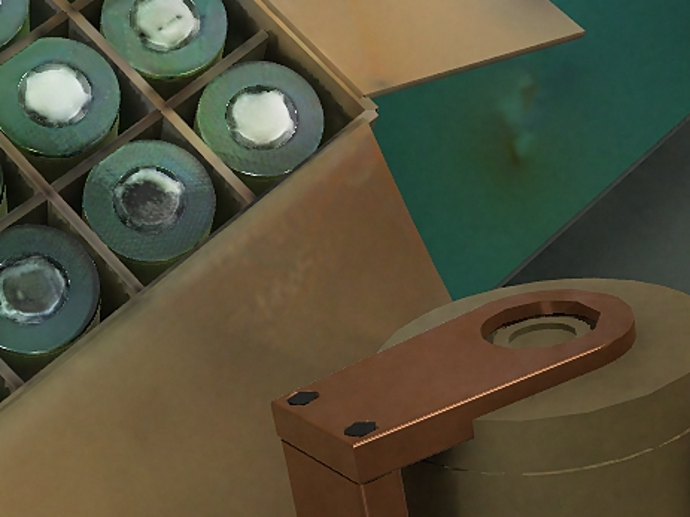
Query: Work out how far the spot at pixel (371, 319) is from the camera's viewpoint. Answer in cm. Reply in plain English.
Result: I'd estimate 40.9 centimetres.
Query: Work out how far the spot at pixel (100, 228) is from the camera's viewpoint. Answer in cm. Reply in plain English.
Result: Maybe 38.5 centimetres.
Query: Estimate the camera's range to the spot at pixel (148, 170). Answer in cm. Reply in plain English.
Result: The spot at pixel (148, 170) sits about 39.3 centimetres away.
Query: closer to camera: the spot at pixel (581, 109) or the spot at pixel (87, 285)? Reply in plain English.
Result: That's the spot at pixel (87, 285).
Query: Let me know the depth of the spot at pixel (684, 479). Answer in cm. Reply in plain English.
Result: It's roughly 24.8 centimetres from the lens.
